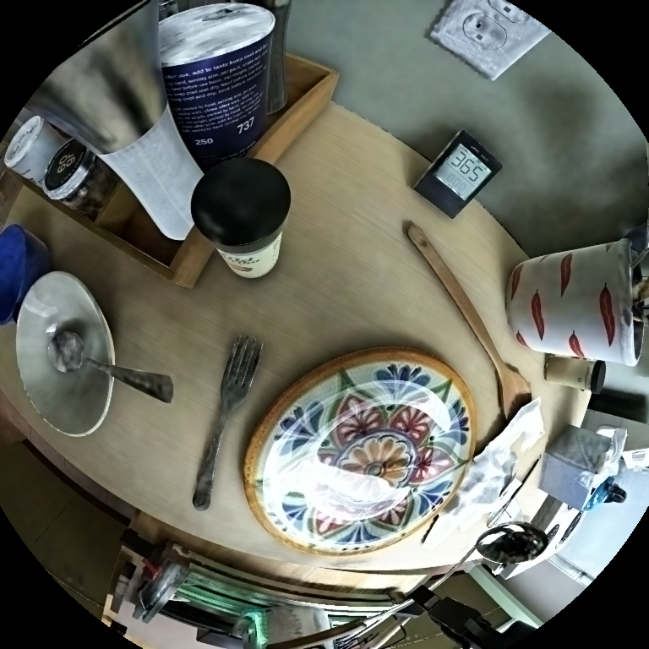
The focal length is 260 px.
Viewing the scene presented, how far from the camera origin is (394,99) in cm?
19.3

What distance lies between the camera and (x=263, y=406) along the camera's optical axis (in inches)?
8.67

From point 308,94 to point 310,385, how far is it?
26.7 cm

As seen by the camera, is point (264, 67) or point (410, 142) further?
point (410, 142)

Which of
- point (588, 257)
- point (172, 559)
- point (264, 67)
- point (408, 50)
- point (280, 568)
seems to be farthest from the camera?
point (280, 568)

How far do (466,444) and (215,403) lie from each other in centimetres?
28.4

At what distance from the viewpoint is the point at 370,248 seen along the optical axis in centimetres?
23.8

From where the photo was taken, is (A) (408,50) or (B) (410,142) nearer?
(A) (408,50)

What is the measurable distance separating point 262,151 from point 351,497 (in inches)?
13.51

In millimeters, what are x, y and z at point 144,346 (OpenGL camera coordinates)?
(-166, -20, -195)

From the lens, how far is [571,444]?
0.296 meters

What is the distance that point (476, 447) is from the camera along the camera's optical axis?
279 mm

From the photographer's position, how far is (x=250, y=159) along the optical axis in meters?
0.108

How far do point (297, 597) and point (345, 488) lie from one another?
0.297 m

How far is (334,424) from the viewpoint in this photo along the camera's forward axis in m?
0.226

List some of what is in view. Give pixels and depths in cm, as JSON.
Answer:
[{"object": "white utensil crock", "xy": [593, 287], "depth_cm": 15.0}, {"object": "small black digital timer", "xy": [460, 183], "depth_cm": 21.3}, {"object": "tissue box", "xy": [575, 465], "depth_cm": 25.0}, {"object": "white salt grinder", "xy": [167, 161], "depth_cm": 10.2}, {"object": "wooden spatula", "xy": [515, 386], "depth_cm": 28.0}, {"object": "colourful patterned round plate", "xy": [408, 445], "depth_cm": 24.6}]

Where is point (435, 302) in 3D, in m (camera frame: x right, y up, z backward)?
(0.119, 0.023, -0.255)

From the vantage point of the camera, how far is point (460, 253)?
26.2 centimetres
